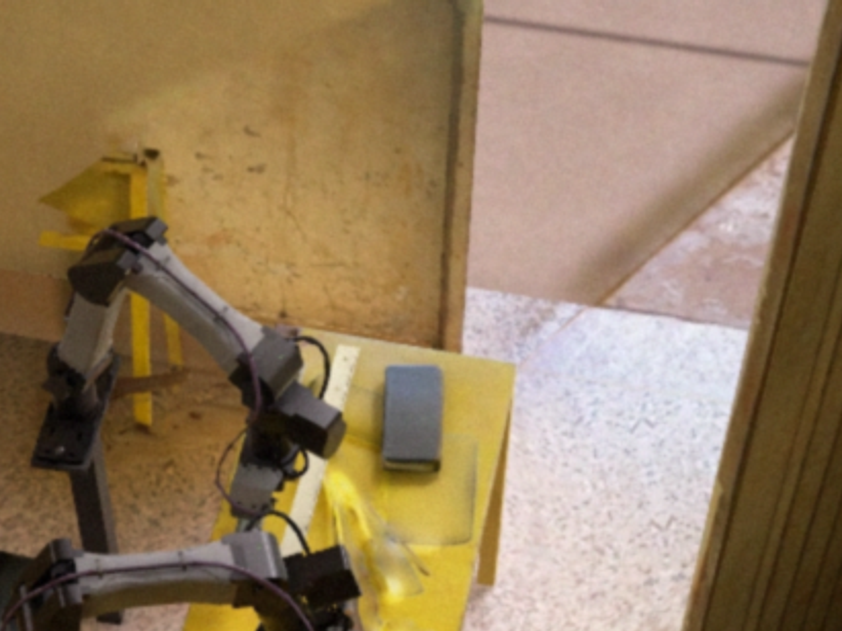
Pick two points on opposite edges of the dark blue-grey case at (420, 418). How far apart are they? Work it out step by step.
Physical size ≈ 8.4 cm
Edge pixels: (383, 417), (442, 419)
Size in the image = √((442 - 383)² + (419 - 417)²) = 59 px
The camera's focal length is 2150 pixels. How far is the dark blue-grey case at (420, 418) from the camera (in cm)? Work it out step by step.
Distance from the camera = focal length × physical size / size in the image = 2150 × 8.4 / 59 = 306.1 cm
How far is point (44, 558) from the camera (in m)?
2.417
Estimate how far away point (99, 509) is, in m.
3.230
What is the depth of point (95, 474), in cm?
315.7
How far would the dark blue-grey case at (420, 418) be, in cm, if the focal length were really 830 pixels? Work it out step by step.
Distance from the camera = focal length × physical size / size in the image = 830 × 8.4 / 59 = 118.2 cm
